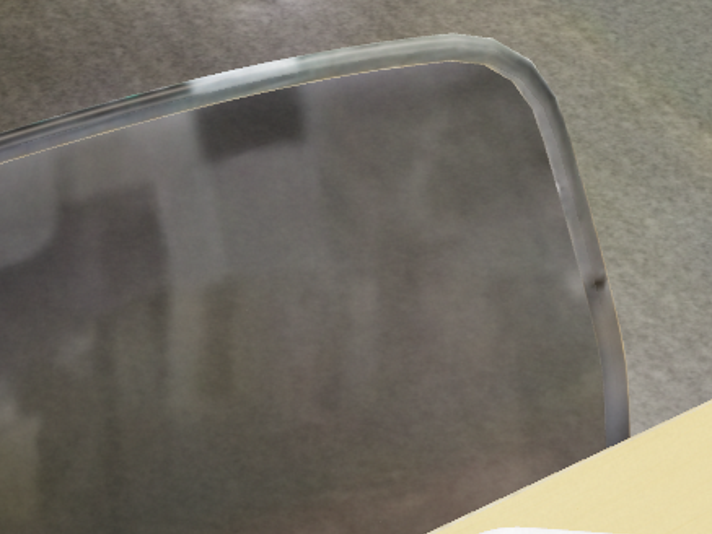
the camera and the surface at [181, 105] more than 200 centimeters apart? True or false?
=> False
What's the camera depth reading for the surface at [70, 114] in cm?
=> Around 74.6 centimeters
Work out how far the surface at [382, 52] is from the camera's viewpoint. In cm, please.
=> Around 78.5 centimeters
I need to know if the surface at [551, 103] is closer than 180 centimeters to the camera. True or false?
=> True
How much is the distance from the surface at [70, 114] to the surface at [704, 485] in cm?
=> Around 29.9 centimeters
